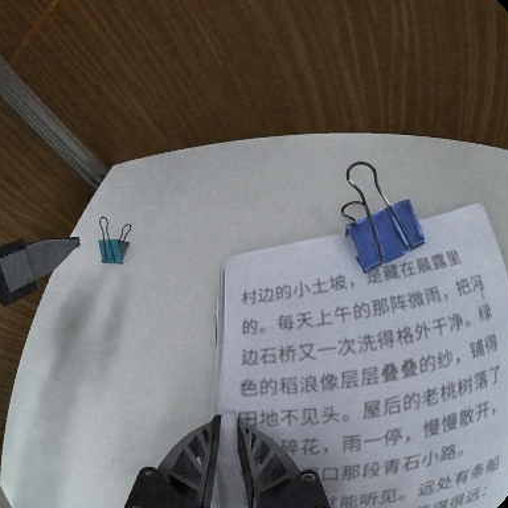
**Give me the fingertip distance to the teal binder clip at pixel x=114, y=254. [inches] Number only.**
9.0

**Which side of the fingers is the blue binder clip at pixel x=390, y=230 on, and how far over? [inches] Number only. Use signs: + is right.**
4.1

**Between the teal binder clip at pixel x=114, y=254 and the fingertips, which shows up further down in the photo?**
the fingertips

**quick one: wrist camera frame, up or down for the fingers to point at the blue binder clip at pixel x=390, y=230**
up

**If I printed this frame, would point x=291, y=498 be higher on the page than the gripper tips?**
no

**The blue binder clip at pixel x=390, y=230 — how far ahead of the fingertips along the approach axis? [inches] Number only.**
0.8

